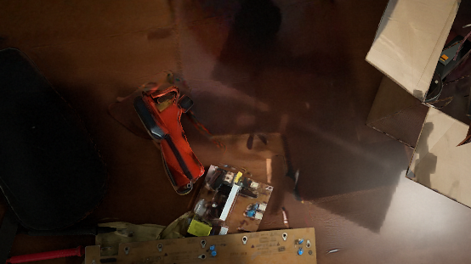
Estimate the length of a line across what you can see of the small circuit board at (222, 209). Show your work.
Real size ≈ 10.8 cm
Edges: (196, 198), (259, 225)
Size in the image = √((259 − 196)² + (225 − 198)²) = 69 px
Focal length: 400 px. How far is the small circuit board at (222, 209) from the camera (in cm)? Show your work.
Depth = focal length × real size ÷ size in the image = 400 × 10.8 ÷ 69 = 62.6 cm
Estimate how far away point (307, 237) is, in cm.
62.9
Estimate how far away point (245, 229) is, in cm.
63.3
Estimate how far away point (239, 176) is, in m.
0.64
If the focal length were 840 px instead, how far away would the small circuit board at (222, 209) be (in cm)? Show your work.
Depth = focal length × real size ÷ size in the image = 840 × 10.8 ÷ 69 = 131.5 cm
